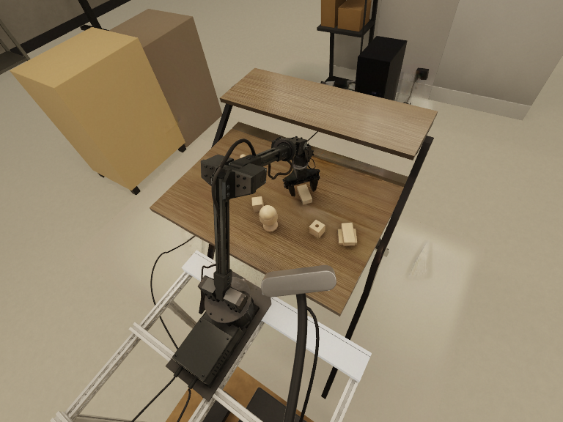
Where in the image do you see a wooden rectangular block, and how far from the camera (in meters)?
(347, 226), 0.787 meters

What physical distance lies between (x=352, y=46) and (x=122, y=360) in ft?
7.83

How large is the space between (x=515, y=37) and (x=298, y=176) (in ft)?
5.94

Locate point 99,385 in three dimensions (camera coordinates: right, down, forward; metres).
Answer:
(-0.407, 0.391, 0.689)

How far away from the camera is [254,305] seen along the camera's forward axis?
0.71 m

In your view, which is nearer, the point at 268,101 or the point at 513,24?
the point at 268,101

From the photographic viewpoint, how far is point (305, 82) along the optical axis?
1.01 meters

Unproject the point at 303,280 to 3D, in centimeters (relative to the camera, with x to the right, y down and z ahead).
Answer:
(2.6, 8.1, 36.1)

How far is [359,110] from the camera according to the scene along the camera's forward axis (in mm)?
893

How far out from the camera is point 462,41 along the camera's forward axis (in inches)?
74.19

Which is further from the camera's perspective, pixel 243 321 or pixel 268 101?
pixel 268 101

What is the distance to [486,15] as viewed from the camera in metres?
1.73

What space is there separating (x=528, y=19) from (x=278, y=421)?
2.23 metres

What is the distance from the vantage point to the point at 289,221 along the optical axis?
84.6cm

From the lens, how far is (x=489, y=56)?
1.87 meters

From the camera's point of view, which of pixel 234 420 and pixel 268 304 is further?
pixel 234 420

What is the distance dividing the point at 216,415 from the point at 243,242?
25.36 inches

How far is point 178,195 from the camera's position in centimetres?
94.7
